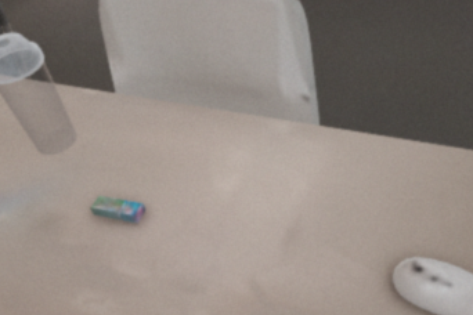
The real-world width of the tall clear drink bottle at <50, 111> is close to 7.5 centimeters.
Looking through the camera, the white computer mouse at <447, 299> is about 63.6 centimeters away.
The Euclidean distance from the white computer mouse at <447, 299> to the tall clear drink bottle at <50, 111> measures 68.1 centimeters.
